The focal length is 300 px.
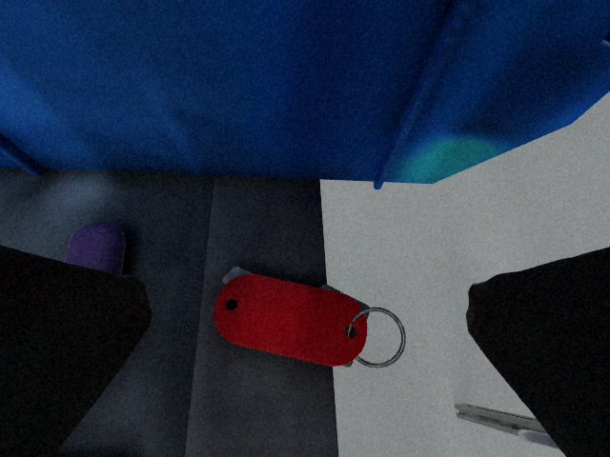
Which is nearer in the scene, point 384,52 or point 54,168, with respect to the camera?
point 384,52

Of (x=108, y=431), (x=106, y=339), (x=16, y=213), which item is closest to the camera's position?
(x=106, y=339)

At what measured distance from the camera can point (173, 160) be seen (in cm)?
11.0

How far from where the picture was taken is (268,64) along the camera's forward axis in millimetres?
74

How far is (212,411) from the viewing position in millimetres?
85

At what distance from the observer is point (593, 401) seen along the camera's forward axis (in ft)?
0.149

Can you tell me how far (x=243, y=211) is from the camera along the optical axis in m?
0.112

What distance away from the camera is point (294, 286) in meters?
0.095

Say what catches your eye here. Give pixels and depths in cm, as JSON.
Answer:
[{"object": "red key tag", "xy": [340, 334], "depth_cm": 9.0}]

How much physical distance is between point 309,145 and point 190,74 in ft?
0.134

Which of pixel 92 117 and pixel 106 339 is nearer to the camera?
pixel 106 339

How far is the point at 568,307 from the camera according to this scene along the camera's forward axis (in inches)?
1.94

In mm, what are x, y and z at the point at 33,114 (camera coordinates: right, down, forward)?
(-83, -35, 90)

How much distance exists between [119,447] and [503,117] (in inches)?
5.65

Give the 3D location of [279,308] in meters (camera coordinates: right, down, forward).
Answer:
(-0.008, 0.025, 0.092)

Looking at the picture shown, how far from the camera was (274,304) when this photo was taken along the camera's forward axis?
0.093 m

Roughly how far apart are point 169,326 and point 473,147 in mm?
116

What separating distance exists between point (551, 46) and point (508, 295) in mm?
58
